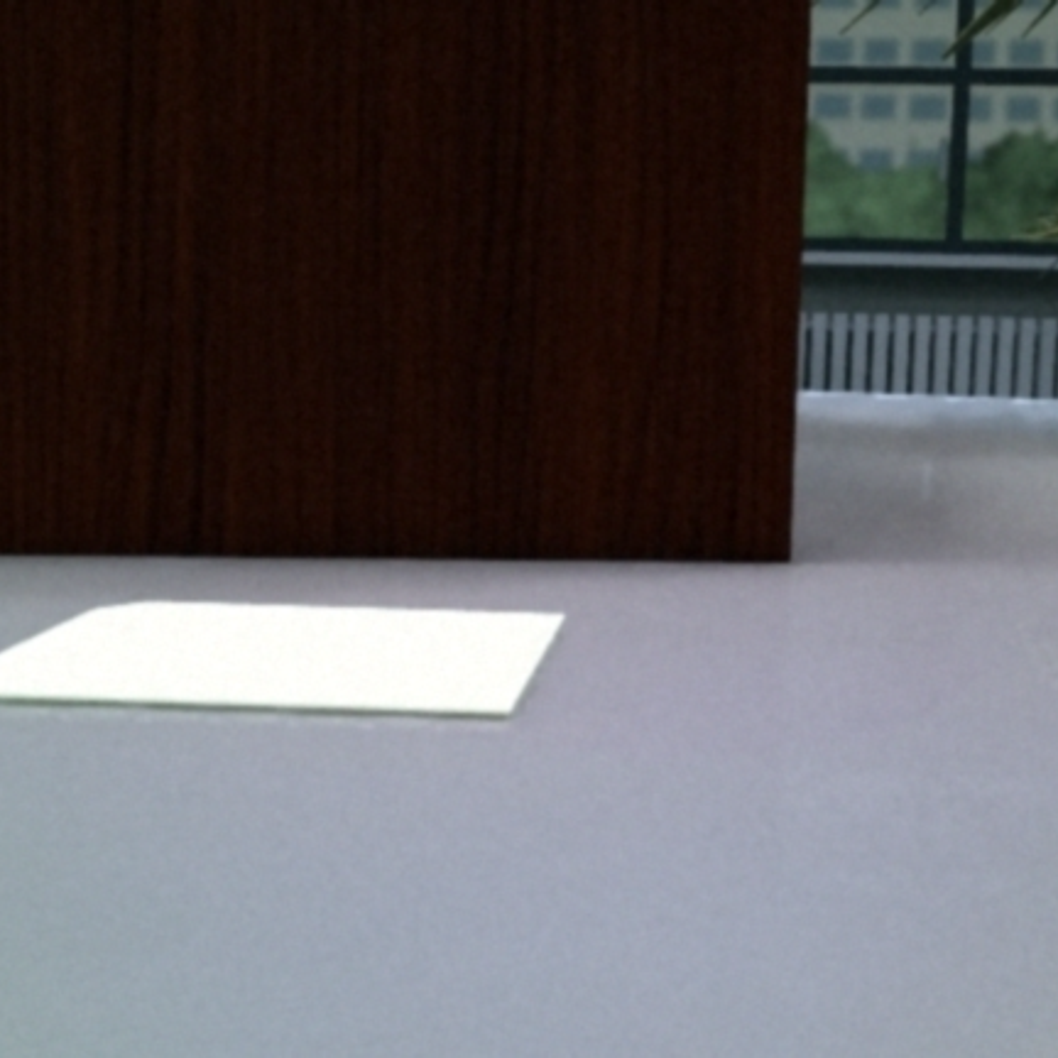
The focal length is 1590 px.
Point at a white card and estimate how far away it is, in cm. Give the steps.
Location: (263, 664)
Opposite edges: (12, 647), (536, 664)
Span in pixels = sqrt((536 - 12)^2 + (664 - 647)^2) = 524 px
Real span ≈ 11.4 cm
Distance = focal length * real span / span in pixels = 1590 * 11.4 / 524 = 34.6 cm
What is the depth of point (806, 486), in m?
0.683
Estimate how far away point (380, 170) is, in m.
0.457
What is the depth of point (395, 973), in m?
0.191
